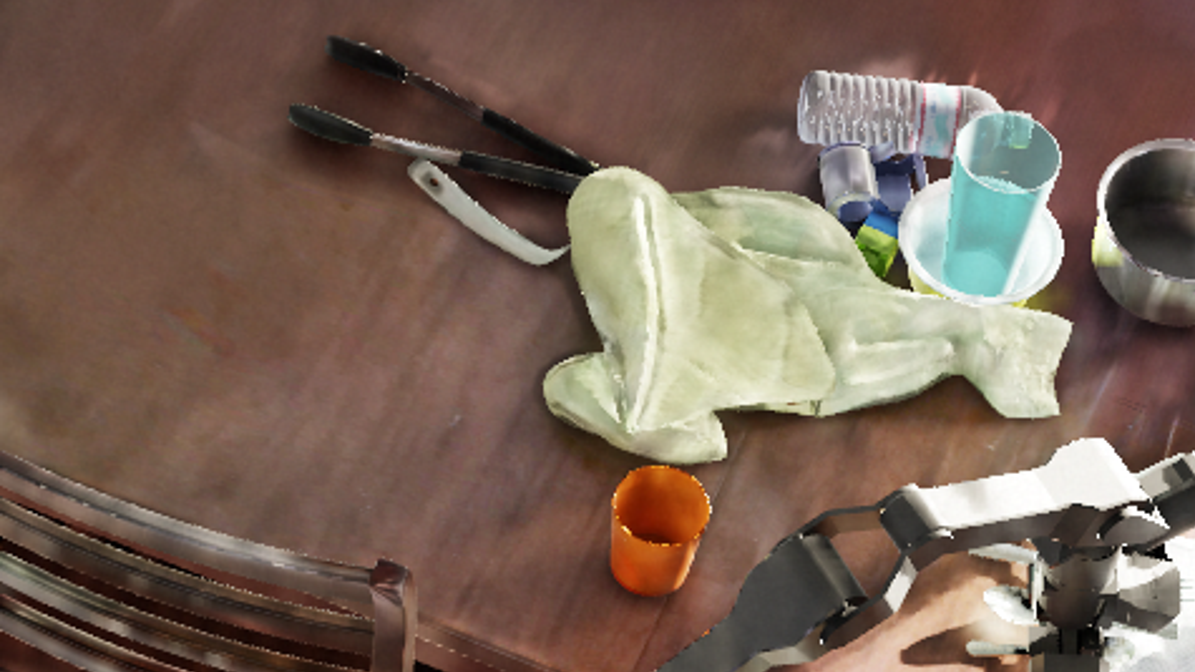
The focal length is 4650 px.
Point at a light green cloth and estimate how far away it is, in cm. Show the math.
Pixel: (718, 315)
Endpoints: (589, 306), (1054, 379)
Size in the image = √((1054 - 589)² + (379 - 306)²) = 471 px
Real size ≈ 39.0 cm
Distance = focal length · real size / size in the image = 4650 · 39.0 / 471 = 385.0 cm
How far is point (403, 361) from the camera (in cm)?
377.7
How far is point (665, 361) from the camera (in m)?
3.736
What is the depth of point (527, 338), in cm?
380.8
